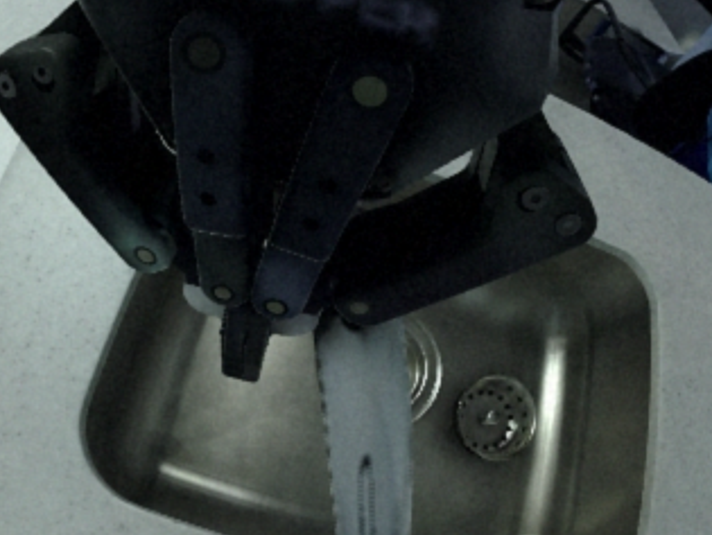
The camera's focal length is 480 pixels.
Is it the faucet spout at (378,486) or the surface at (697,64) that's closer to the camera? the faucet spout at (378,486)
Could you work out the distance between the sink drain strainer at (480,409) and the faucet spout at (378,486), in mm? around 327 mm
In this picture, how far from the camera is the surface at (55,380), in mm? around 225 mm
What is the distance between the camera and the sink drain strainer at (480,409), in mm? around 428 mm
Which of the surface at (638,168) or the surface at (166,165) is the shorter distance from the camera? the surface at (166,165)
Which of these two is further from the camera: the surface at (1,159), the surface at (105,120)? the surface at (1,159)
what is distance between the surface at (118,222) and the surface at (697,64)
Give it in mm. around 1004 mm
